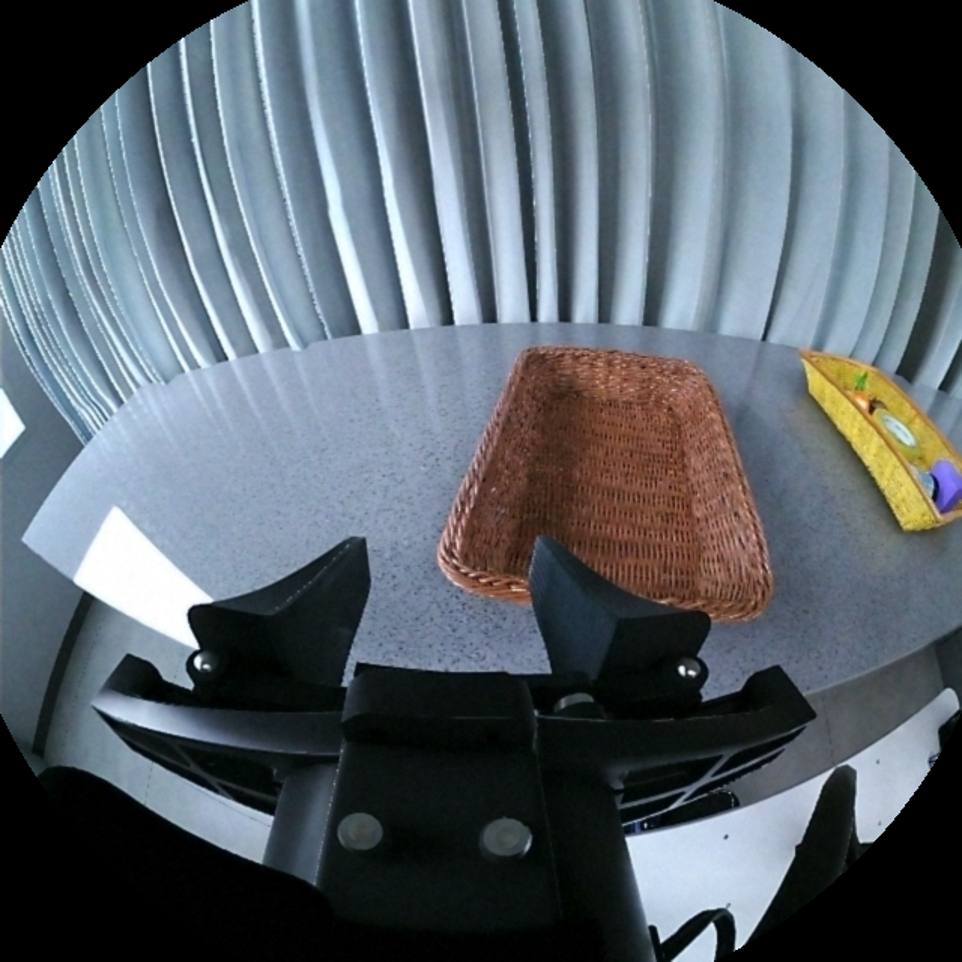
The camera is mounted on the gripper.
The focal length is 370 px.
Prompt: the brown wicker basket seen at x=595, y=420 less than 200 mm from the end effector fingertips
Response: No

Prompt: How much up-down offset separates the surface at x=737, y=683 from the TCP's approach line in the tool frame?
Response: Down: 148 mm

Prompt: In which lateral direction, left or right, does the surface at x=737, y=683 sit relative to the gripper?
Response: Right

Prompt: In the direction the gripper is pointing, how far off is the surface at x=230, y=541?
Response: 204 mm

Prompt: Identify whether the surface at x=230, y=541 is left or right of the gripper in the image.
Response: Left

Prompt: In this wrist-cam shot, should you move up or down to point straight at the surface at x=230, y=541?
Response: Down

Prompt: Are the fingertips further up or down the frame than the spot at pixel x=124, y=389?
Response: Down

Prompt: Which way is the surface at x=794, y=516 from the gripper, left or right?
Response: Right

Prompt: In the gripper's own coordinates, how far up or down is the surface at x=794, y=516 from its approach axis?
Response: Down: 74 mm

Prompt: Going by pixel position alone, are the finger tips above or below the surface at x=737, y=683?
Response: Above

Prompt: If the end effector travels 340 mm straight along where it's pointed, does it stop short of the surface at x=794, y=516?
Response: No

